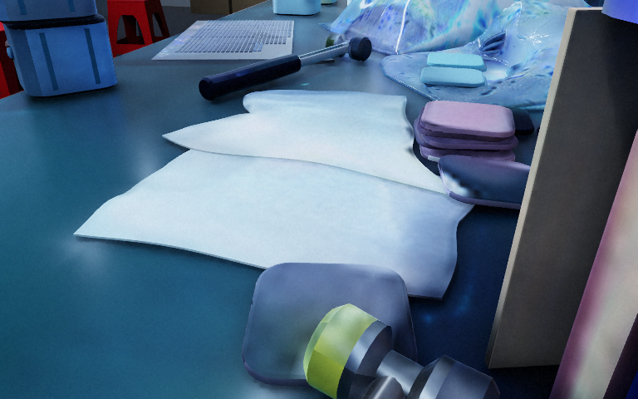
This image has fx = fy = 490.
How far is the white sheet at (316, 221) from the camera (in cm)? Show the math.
Physical size ≈ 19.5 cm
Endpoints: (132, 188), (456, 247)
Size in the image = √((456 - 132)² + (247 - 188)²) = 329 px
Depth = focal length × physical size / size in the image = 490 × 19.5 / 329 = 29.0 cm
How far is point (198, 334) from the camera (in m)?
0.20
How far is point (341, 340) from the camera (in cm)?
15.2
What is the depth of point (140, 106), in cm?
45.8
